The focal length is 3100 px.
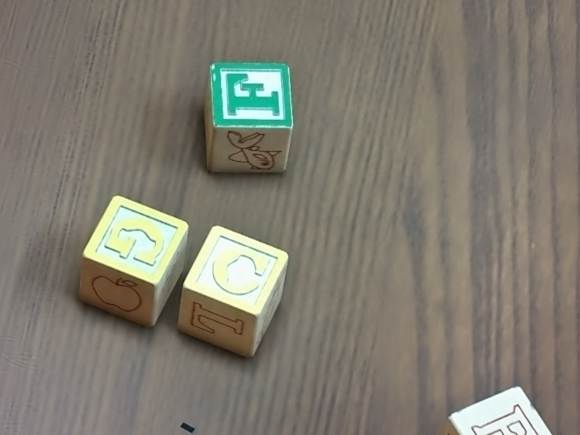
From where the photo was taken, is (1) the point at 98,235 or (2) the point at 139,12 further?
(2) the point at 139,12

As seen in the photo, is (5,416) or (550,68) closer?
(5,416)

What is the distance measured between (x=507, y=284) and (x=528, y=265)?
13 mm

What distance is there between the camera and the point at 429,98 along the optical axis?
1207 mm

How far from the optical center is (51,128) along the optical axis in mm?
1182

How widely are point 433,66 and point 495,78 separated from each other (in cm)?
2.5

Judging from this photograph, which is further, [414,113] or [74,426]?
[414,113]

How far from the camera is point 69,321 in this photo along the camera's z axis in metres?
1.133

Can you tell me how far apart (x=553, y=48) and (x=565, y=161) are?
5.5 cm

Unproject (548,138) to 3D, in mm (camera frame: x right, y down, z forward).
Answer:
(100, -31, 1202)

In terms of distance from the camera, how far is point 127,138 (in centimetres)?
118.2

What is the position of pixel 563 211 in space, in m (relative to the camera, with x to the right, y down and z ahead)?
(0.104, -0.002, 1.183)

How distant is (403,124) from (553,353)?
0.115 metres

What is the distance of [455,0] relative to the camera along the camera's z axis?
48.68 inches

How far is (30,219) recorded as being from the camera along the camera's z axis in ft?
3.796

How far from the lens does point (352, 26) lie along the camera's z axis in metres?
1.224

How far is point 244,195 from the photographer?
1.173 meters

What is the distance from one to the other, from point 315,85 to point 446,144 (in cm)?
5.6

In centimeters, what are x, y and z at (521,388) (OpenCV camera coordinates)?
(8.5, 6.3, 113.6)

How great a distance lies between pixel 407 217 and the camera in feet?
3.853

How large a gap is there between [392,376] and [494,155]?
0.363 feet
